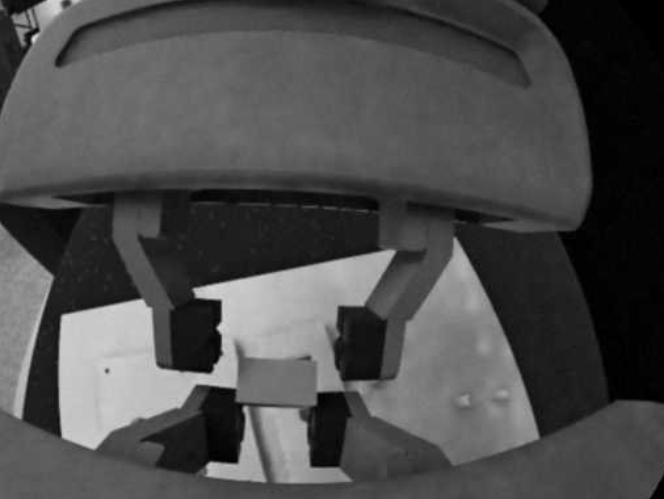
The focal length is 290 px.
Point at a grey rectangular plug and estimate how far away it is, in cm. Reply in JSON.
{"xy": [273, 386], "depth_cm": 7.2}
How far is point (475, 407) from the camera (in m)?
0.18
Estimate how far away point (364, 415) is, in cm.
6.6
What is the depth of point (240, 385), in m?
0.07
